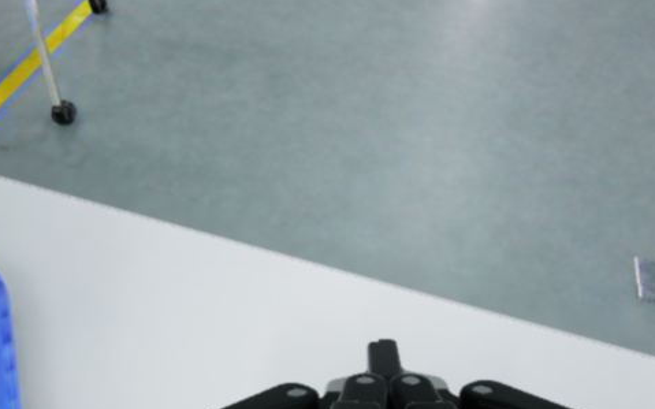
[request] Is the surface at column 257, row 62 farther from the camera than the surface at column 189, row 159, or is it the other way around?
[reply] surface at column 257, row 62
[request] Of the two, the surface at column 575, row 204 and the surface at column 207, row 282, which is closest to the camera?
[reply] surface at column 207, row 282
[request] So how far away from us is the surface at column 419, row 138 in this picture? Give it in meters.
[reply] 1.49
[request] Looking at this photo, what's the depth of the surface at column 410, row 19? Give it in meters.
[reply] 1.80
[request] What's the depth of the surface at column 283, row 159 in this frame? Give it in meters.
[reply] 1.43
